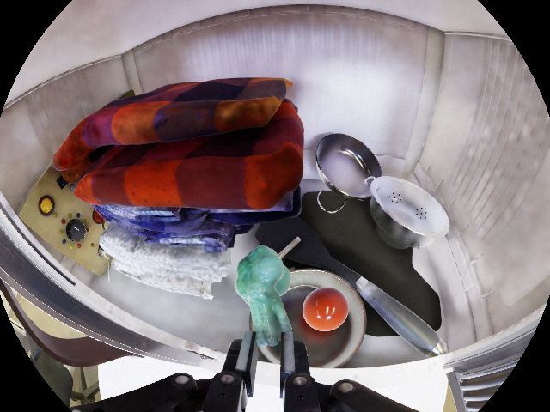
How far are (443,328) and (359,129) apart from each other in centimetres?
26.6

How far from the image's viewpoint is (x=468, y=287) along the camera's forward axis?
0.368 ft

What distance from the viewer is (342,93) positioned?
0.216 metres

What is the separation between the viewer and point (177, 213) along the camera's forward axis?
0.376 ft

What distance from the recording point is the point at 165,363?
309 millimetres

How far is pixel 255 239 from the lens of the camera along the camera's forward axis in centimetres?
23.2

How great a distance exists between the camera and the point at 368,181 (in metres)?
0.233

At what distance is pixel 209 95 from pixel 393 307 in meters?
0.218

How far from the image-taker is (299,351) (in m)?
0.082

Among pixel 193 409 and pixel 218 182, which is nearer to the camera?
pixel 193 409

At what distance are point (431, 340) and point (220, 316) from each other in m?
0.187

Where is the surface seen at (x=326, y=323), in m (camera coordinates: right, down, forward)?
(0.038, 0.086, 0.125)

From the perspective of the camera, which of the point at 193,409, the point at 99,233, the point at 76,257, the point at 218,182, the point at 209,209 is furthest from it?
the point at 99,233

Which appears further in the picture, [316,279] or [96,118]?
[316,279]

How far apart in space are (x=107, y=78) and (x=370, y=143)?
1.352ft

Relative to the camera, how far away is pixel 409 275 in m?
0.176

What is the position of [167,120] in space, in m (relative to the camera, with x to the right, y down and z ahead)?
(-0.067, -0.053, 0.103)
